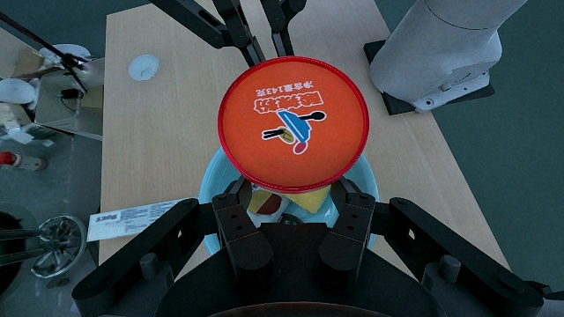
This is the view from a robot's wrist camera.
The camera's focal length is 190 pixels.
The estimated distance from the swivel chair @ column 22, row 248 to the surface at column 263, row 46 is 33 inches.
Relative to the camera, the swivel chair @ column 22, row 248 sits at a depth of 20 inches.
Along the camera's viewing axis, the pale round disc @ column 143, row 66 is 17 inches out.
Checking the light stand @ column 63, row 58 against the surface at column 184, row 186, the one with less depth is the surface at column 184, row 186.
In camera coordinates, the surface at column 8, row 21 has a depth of 28 inches.
